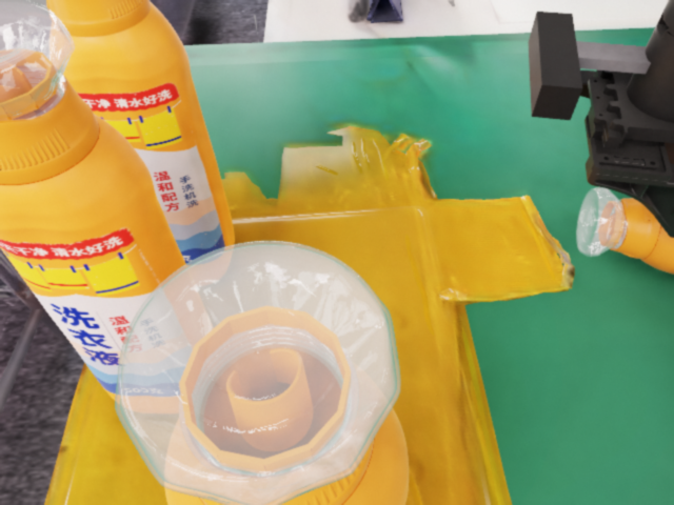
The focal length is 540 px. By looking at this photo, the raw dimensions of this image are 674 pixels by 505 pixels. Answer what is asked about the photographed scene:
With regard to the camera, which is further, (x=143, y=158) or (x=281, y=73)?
(x=281, y=73)

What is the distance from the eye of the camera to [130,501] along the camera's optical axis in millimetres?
376

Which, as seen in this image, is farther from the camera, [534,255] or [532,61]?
[534,255]

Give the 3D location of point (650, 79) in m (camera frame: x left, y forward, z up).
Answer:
(-0.208, 0.357, 0.115)

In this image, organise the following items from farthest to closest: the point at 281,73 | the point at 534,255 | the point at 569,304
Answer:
the point at 281,73, the point at 534,255, the point at 569,304

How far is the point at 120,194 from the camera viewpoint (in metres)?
0.254

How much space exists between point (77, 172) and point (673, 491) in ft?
1.412

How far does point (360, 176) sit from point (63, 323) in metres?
0.351

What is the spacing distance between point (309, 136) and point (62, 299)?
1.294ft

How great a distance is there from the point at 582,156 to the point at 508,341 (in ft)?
0.876

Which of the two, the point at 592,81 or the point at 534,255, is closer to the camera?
the point at 592,81

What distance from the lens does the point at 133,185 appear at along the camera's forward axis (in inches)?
10.27

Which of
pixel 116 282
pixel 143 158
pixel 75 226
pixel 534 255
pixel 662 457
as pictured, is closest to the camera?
pixel 75 226

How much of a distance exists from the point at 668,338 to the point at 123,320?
0.430 m

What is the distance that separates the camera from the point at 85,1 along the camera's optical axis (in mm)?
292

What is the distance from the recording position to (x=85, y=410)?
0.422 m

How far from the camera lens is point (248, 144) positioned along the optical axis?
623 mm

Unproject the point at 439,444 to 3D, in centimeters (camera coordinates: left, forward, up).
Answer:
(-7.6, 39.7, -14.2)

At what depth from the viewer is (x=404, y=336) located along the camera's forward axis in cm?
45.5

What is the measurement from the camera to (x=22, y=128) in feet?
0.707

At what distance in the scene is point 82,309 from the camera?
29.6cm

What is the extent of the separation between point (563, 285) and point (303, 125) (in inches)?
13.50

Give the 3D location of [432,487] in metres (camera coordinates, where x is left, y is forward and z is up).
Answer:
(-0.067, 0.378, -0.166)
